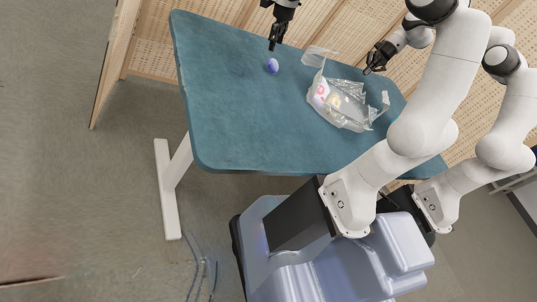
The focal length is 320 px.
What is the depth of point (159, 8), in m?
1.537
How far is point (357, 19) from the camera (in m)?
1.919
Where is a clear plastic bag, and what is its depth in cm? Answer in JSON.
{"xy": [353, 110], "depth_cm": 145.3}
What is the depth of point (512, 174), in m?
1.103
